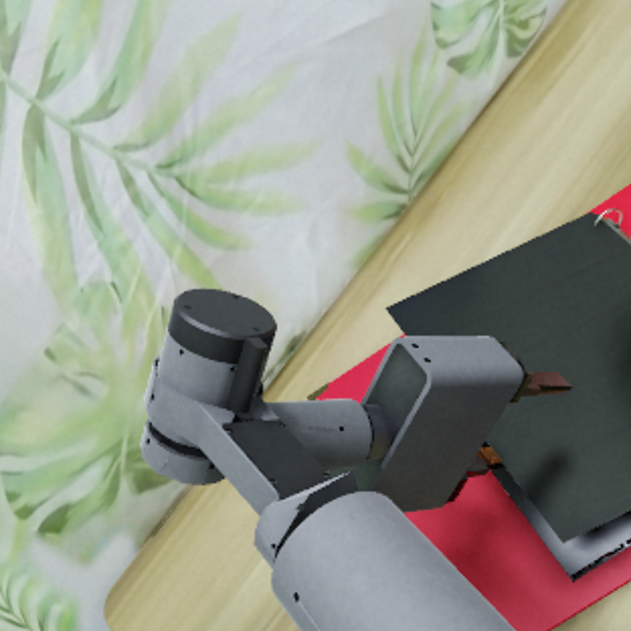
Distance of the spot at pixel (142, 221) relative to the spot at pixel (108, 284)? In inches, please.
around 2.5 inches

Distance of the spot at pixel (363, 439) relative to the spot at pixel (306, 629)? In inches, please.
around 8.2 inches

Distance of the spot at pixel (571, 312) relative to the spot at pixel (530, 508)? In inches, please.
around 6.9 inches

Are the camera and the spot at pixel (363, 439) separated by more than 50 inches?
nope

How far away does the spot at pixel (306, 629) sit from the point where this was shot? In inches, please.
around 15.8 inches

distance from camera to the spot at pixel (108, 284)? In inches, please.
around 28.9 inches

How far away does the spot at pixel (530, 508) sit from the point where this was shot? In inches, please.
around 29.6 inches

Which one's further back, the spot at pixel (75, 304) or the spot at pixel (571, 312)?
the spot at pixel (571, 312)

